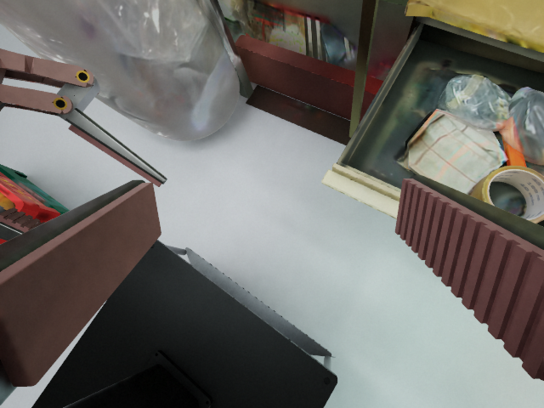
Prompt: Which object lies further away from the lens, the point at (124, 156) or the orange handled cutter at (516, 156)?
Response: orange handled cutter at (516, 156)

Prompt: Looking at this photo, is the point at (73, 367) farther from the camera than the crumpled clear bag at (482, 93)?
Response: Yes.

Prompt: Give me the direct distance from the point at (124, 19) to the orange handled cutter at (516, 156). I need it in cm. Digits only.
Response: 88.8

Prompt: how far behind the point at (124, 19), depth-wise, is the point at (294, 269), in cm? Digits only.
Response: 28.2

